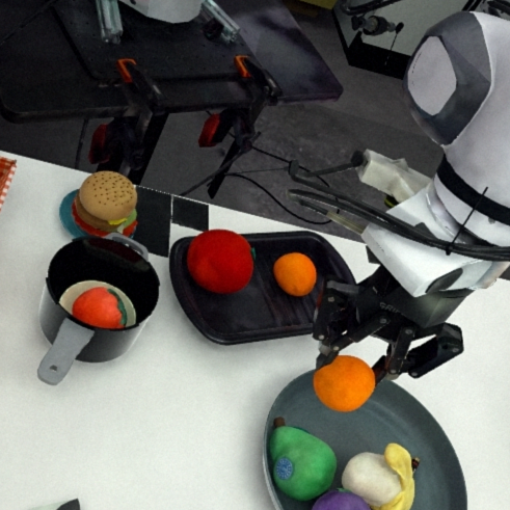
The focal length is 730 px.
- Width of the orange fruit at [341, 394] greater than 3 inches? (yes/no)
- No
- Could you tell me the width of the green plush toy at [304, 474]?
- 2.9 inches
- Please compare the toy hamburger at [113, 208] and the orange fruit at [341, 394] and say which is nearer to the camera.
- The orange fruit
